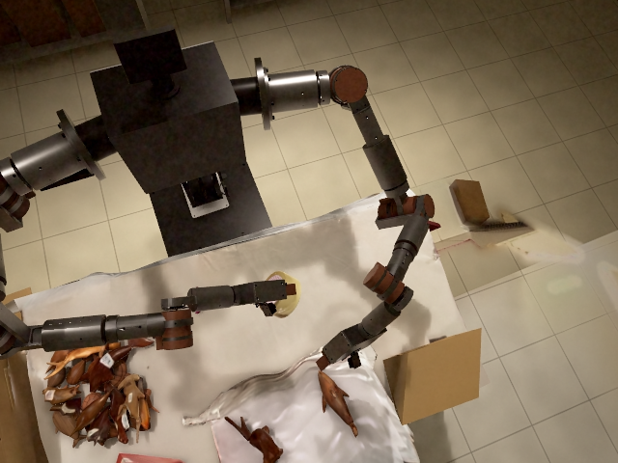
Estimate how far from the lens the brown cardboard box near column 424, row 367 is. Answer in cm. That's 105 cm.
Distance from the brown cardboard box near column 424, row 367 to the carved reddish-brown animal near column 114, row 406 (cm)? About 85 cm apart.
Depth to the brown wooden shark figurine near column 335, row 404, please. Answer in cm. Somewhere near 120 cm.
